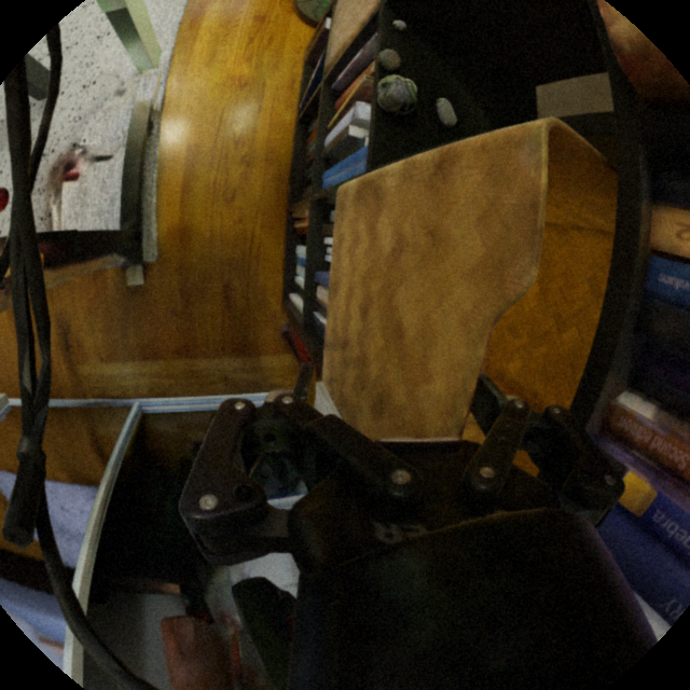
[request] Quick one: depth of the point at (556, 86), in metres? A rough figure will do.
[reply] 0.35 metres.
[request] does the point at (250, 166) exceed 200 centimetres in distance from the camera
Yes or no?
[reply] No.
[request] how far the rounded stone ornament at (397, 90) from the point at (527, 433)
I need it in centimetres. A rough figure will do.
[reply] 43 centimetres.
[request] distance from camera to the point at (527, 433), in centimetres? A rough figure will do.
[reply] 11 centimetres.
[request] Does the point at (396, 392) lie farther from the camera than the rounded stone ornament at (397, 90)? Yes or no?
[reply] No.
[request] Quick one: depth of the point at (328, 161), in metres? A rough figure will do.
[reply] 0.65 metres.
